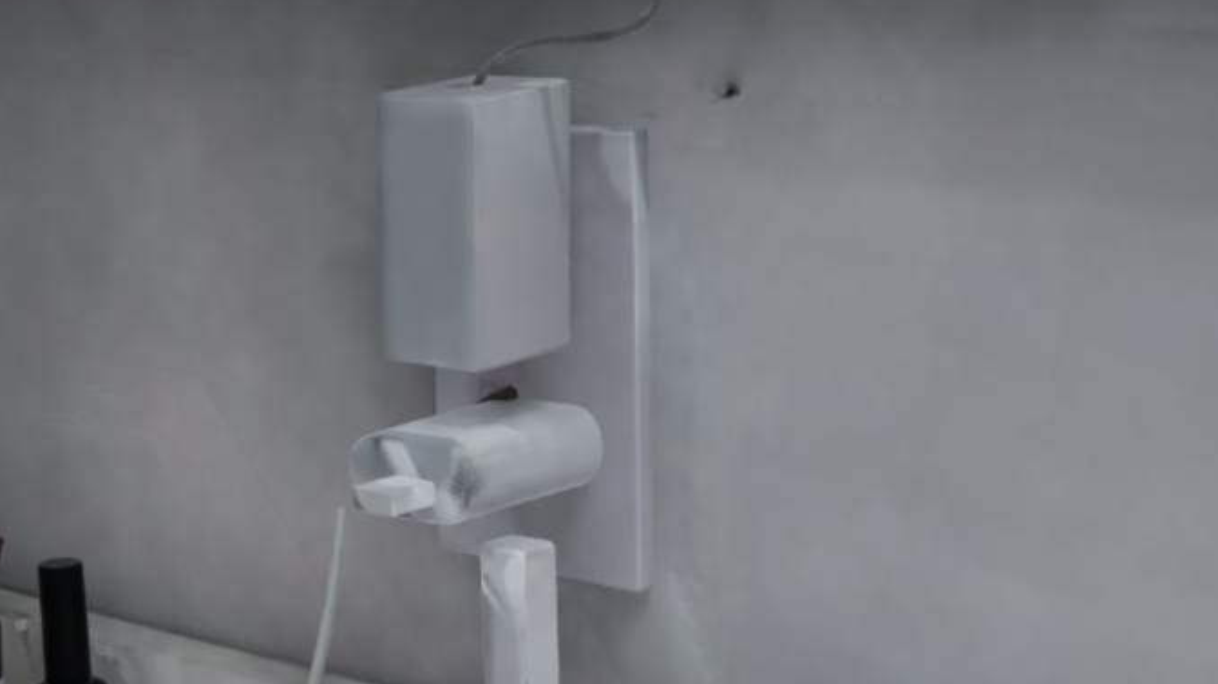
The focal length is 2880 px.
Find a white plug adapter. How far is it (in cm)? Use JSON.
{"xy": [424, 480], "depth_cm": 78.5}
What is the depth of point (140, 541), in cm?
98.7
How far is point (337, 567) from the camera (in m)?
0.771
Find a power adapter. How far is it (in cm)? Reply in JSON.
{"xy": [511, 149], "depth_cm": 77.1}
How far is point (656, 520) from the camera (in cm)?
81.3
